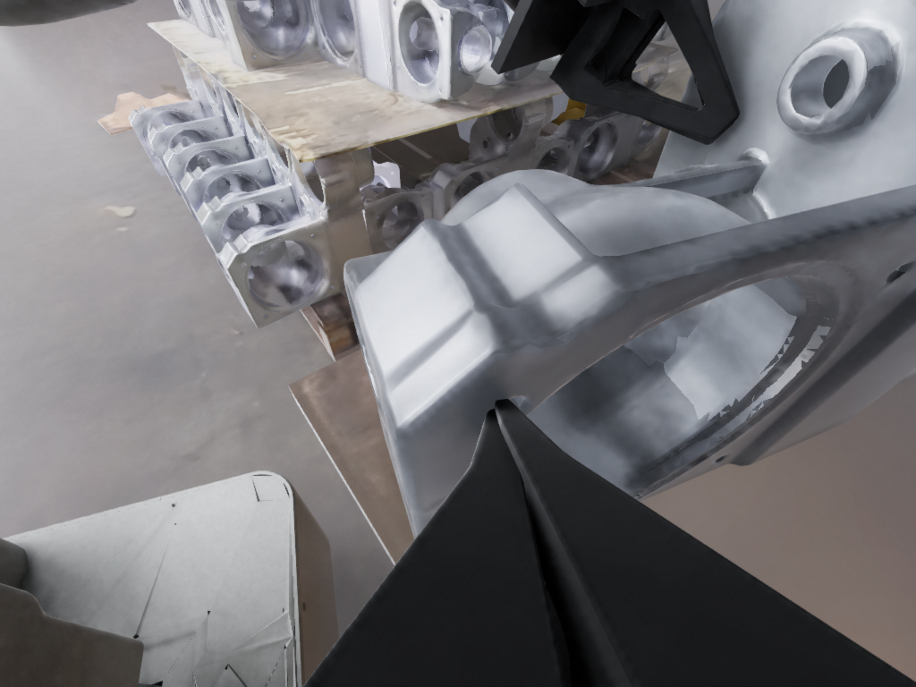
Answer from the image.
where's the spot at pixel (x=742, y=13) from the tool tip, lateral vertical and depth
A. 115 mm to the left / 103 mm down / 152 mm forward
B. 115 mm to the right / 103 mm down / 152 mm forward
C. 115 mm to the right / 103 mm up / 152 mm forward
D. 115 mm to the left / 103 mm up / 152 mm forward
Answer: C
where's the spot at pixel (x=869, y=257) from the tool tip, lateral vertical and depth
A. 104 mm to the left / 31 mm down / 33 mm forward
B. 104 mm to the left / 31 mm up / 33 mm forward
C. 104 mm to the right / 31 mm up / 33 mm forward
D. 104 mm to the right / 31 mm down / 33 mm forward
Answer: C
where's the spot at pixel (x=689, y=44) from the tool tip, lateral vertical and depth
A. 93 mm to the right / 91 mm up / 146 mm forward
B. 93 mm to the left / 91 mm up / 146 mm forward
C. 93 mm to the left / 91 mm down / 146 mm forward
D. 93 mm to the right / 91 mm down / 146 mm forward
Answer: A
